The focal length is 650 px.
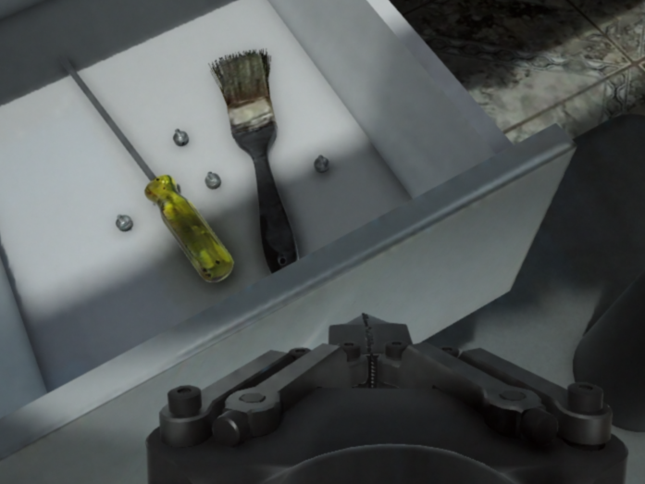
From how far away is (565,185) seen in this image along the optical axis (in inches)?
33.96

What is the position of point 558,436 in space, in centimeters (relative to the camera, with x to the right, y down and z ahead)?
(4.6, 3.8, 12.8)

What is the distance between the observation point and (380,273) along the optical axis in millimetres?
284

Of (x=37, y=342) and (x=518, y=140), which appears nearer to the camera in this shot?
(x=37, y=342)

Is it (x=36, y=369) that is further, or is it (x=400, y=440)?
(x=36, y=369)

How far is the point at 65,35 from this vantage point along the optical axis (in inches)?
21.34

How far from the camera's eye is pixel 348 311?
302 mm

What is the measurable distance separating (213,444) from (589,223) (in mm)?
802

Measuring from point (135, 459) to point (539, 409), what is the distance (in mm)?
246

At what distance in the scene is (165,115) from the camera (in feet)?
1.628

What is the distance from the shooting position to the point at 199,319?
0.848 feet

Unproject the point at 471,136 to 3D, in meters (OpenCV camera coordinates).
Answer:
(0.073, -0.052, 0.317)

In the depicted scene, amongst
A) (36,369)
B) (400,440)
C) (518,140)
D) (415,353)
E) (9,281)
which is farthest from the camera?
(518,140)

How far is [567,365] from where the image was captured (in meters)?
0.757

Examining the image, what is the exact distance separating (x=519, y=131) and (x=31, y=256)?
3.232ft

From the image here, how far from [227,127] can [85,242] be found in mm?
131

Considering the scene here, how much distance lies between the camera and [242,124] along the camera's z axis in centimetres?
47.4
